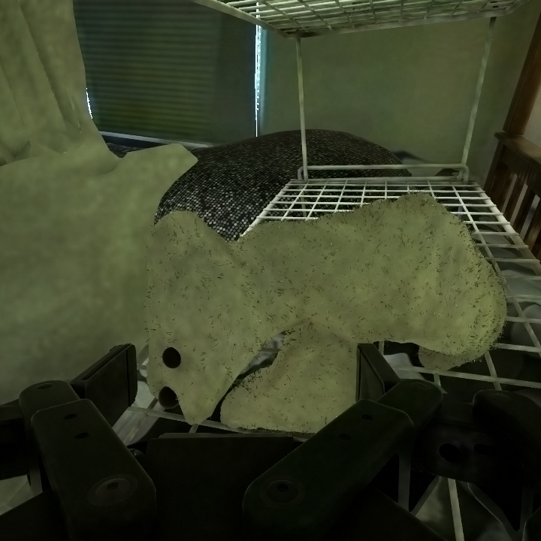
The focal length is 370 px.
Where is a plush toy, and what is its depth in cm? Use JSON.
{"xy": [223, 293], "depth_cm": 14.0}
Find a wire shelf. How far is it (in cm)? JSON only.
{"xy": [267, 24], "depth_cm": 38.5}
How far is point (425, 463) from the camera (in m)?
0.094
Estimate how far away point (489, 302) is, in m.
0.168
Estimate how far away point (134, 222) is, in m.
0.178
